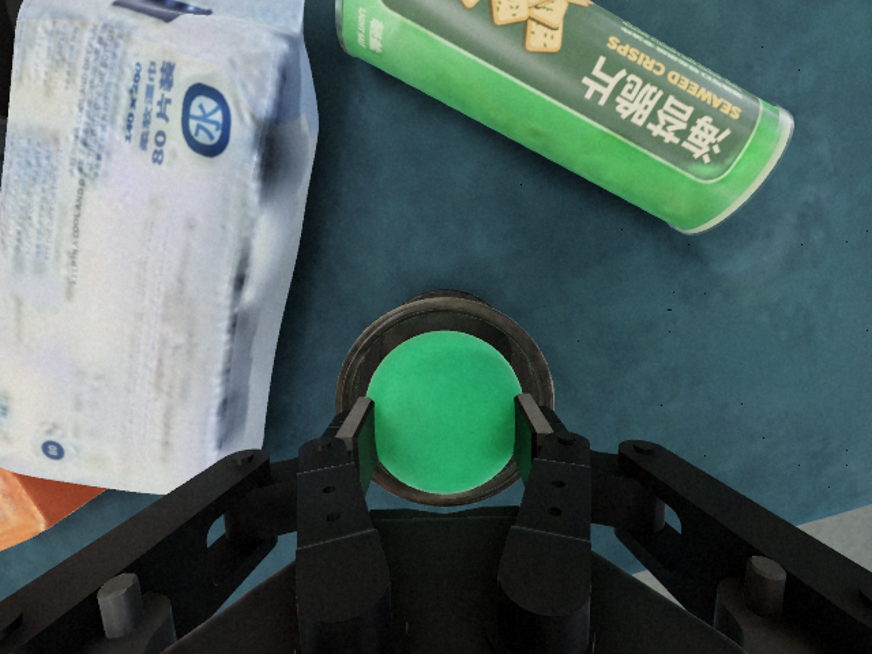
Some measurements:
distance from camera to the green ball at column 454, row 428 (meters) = 0.130
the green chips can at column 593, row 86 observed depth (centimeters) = 16.6
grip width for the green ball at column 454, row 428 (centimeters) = 4.9
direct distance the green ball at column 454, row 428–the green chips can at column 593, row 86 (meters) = 0.149
